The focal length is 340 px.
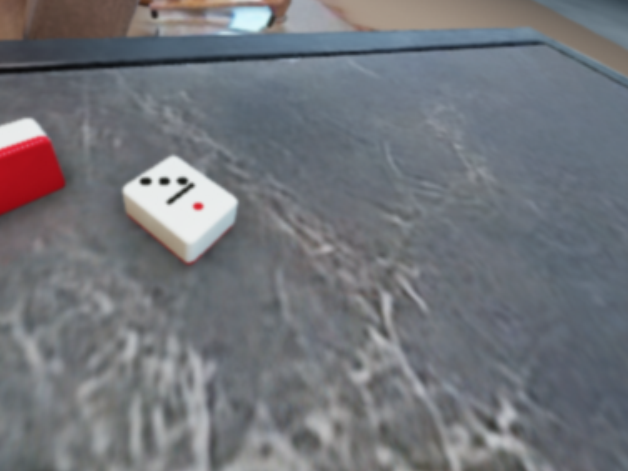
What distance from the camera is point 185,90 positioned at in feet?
0.47

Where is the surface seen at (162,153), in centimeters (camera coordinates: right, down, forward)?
(-5.9, -3.2, 11.9)

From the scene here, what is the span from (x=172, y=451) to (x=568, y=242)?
6.03 inches

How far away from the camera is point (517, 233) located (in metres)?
0.15

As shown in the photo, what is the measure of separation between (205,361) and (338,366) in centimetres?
3.4

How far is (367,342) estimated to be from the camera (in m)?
0.10

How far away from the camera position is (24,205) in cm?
9.1

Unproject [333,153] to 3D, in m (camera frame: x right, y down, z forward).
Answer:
(0.006, -0.037, 0.147)

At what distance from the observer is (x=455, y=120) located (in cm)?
18.9

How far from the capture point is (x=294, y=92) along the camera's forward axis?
0.17 metres

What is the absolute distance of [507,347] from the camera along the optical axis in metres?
0.12

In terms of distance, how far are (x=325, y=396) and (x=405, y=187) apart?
8.7 centimetres

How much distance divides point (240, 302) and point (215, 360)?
16 millimetres

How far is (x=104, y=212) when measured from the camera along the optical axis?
99 millimetres

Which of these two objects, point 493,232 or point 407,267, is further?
point 493,232

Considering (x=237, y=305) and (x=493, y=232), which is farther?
(x=493, y=232)

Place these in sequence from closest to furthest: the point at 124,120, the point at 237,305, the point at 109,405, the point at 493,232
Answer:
1. the point at 109,405
2. the point at 237,305
3. the point at 124,120
4. the point at 493,232

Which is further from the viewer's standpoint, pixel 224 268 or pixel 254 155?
pixel 254 155

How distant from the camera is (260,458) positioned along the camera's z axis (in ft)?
0.27

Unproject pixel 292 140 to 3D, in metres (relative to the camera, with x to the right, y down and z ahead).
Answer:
(-0.011, -0.043, 0.144)

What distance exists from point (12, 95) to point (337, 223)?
14.1 cm

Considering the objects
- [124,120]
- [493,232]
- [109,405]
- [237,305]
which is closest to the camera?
[109,405]

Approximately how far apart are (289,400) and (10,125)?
106mm
